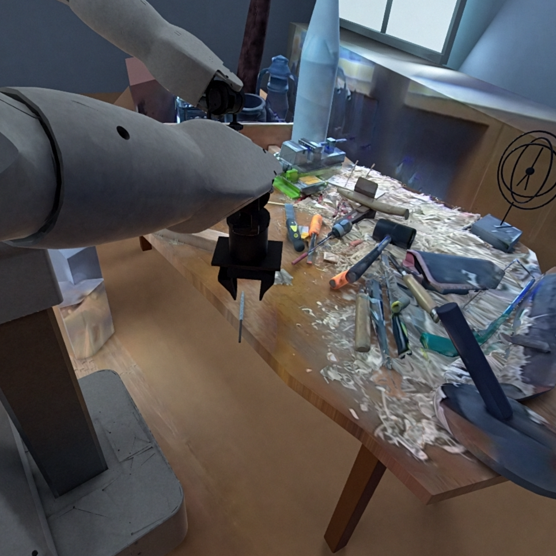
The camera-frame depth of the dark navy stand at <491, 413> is twenty-four inches.
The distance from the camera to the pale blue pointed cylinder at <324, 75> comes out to forty-six inches.
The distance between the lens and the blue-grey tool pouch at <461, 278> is thirty-four inches.
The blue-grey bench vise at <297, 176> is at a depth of forty-six inches.
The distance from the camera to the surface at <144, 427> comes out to forty-three inches.
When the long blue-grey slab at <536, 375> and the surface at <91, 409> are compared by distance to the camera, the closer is the long blue-grey slab at <536, 375>.
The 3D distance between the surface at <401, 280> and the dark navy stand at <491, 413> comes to thirteen inches.
